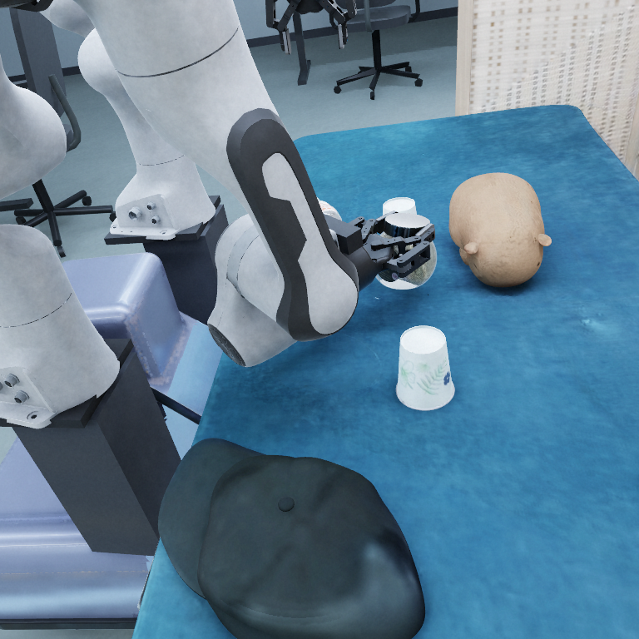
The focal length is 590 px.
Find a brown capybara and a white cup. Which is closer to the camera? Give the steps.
Brown capybara: pixel (511, 247), depth ~ 81.8 cm
White cup: pixel (418, 386), depth ~ 69.3 cm
Comparison: 69.3 < 81.8
Closer to the camera: white cup
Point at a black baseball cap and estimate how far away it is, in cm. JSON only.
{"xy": [326, 542], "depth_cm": 48.6}
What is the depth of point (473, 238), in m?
0.851
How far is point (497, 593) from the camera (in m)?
0.520
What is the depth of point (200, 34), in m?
0.436
